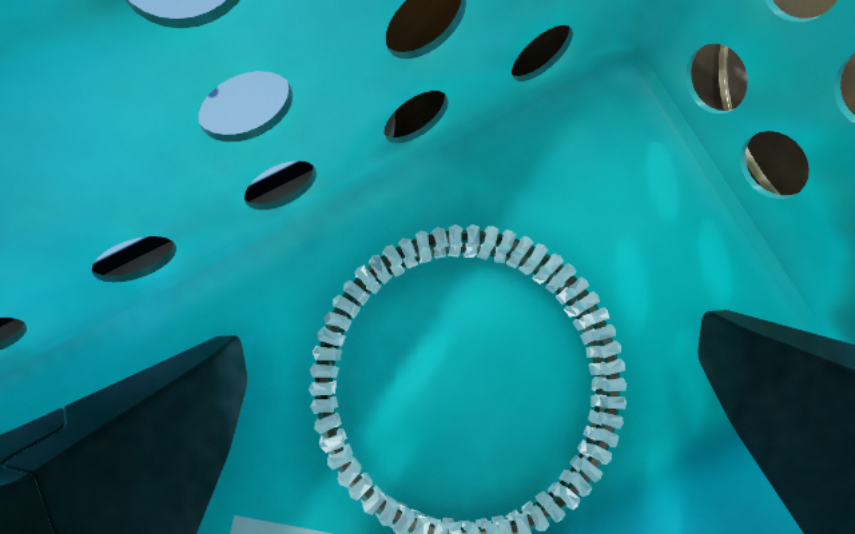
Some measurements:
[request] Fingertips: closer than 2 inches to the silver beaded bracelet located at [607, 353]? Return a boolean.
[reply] True
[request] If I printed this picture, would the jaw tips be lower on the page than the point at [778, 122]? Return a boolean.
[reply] True
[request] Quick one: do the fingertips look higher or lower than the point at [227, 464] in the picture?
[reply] Higher
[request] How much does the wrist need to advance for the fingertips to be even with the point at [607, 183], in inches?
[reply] 1.5 inches
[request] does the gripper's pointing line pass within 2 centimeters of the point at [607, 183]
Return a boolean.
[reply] False
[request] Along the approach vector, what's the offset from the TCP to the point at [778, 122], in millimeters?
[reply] 22 millimeters
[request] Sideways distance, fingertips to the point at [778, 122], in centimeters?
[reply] 6.3 centimeters to the right
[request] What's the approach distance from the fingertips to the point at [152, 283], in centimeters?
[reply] 1.6 centimeters
